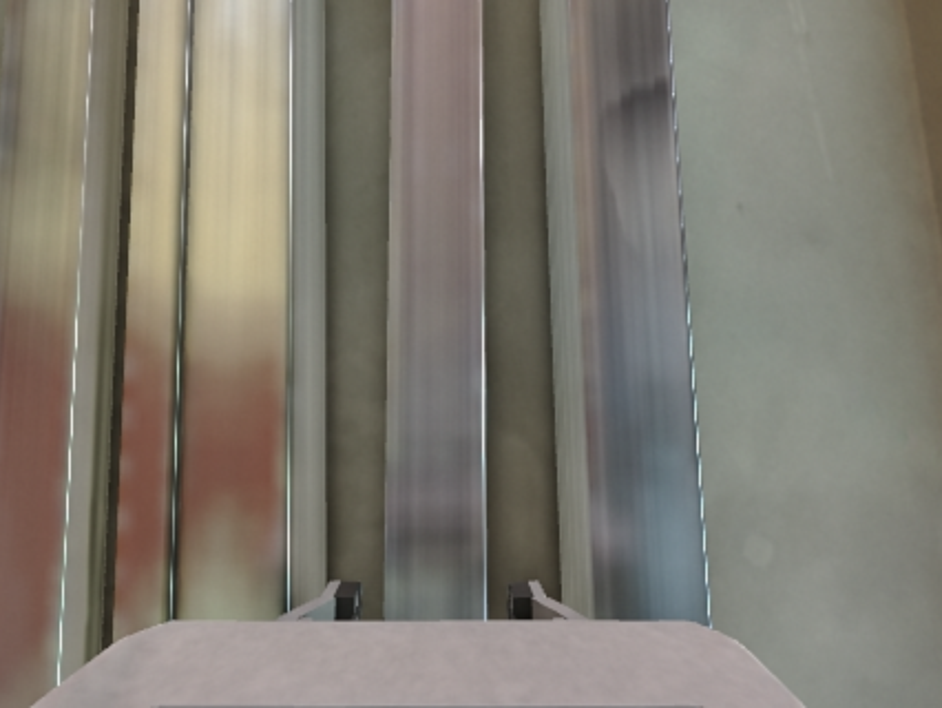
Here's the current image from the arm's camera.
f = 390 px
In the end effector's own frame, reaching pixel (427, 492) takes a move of 3mm left, 46mm up and 6mm forward.
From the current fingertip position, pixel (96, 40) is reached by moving 189mm left, 290mm up and 10mm forward.
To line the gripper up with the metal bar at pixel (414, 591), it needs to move 10mm left.
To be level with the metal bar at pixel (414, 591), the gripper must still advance 6mm.
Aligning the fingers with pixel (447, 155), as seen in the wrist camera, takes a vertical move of 221mm up.
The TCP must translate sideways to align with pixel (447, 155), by 7mm right.
